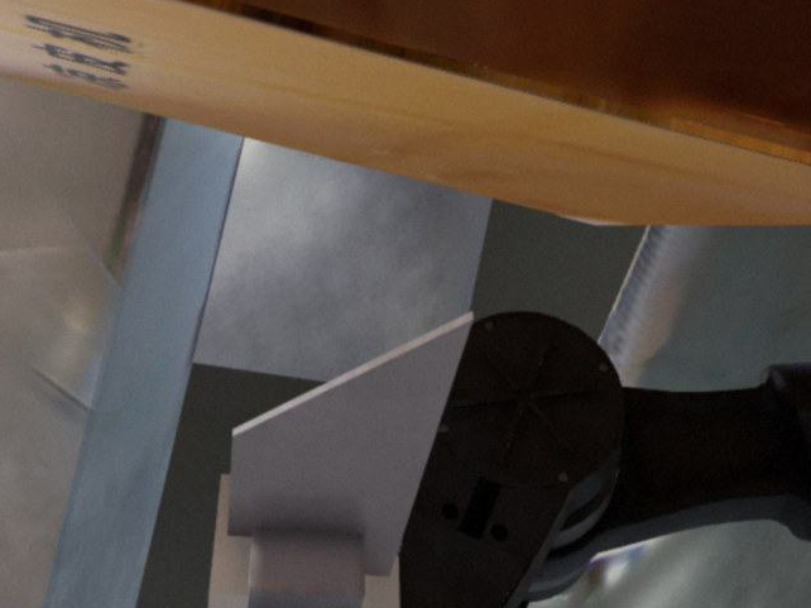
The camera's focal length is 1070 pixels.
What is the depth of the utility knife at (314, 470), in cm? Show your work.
Physical size ≈ 1.5 cm
Edges: (231, 452), (416, 494)
Size in pixels = √((416 - 231)² + (494 - 452)²) = 190 px
Depth = focal length × physical size / size in pixels = 1070 × 1.5 / 190 = 8.4 cm
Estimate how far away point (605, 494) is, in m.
0.421
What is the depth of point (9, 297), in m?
1.226
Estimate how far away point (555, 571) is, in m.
0.444
